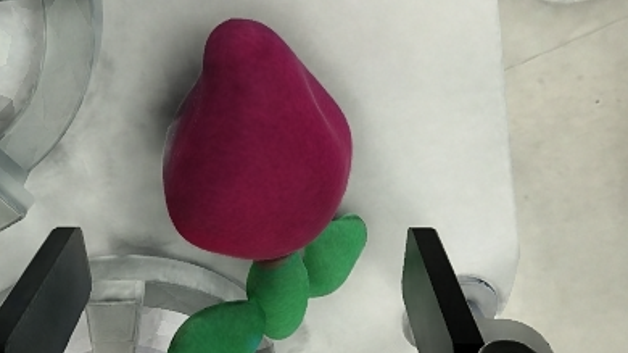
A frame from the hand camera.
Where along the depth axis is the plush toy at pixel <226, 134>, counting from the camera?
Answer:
12 cm
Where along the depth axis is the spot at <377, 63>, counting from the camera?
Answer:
17 cm
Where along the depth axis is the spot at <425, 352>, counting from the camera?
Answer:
12 cm
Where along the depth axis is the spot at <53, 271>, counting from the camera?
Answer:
11 cm
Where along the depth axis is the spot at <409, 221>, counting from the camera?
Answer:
21 cm
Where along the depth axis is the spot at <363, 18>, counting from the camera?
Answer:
16 cm
